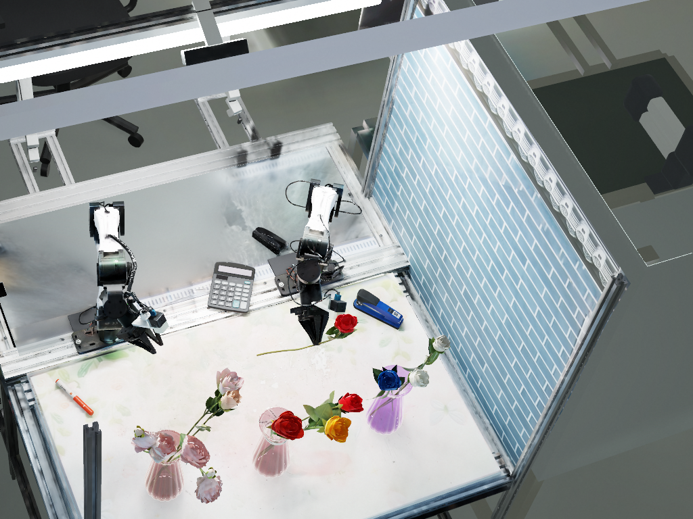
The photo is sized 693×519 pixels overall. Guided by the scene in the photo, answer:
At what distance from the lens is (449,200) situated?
12.945 ft

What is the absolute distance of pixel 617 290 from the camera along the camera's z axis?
126.39 inches

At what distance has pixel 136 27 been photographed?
11.285 feet

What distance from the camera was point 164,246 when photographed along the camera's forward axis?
13.914 ft

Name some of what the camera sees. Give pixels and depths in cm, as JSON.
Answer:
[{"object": "cream rose", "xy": [229, 401], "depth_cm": 345.6}, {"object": "calculator", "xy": [231, 290], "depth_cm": 415.2}, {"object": "blue rose", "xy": [386, 382], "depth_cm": 352.0}, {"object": "yellow-orange rose", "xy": [323, 415], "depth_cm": 350.9}, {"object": "red rose", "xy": [342, 327], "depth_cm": 349.3}, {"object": "pink rose", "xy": [207, 484], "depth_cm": 336.8}]

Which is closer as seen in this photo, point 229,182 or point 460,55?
point 460,55

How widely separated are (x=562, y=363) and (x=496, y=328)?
327 millimetres

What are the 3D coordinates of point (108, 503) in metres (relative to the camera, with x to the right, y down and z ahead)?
(-0.618, 0.634, 3.728)

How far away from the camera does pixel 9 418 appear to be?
14.035 feet

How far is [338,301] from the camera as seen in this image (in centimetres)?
361.0

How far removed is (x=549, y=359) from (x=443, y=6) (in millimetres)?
946

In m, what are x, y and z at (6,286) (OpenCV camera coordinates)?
(-0.967, 0.078, 4.082)

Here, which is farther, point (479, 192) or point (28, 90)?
point (28, 90)

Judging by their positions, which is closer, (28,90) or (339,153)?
(28,90)

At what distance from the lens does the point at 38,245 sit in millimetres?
4183

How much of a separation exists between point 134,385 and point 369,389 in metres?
0.655

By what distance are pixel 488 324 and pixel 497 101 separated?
2.234ft

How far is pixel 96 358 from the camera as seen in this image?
3985 millimetres
